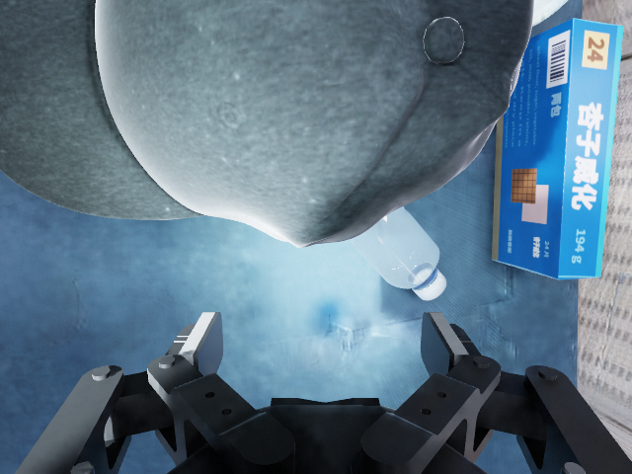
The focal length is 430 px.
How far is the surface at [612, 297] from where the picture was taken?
56.1cm or so.

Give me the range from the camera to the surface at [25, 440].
It's roughly 38.9cm from the lens.

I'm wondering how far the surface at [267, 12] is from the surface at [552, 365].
The distance is about 51.8cm.

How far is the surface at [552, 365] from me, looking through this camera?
Roughly 50.1cm from the viewpoint.

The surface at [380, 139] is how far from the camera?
It's about 15.4cm away.

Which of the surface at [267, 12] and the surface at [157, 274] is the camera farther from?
Farther: the surface at [157, 274]

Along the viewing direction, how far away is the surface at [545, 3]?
34.2cm or so.

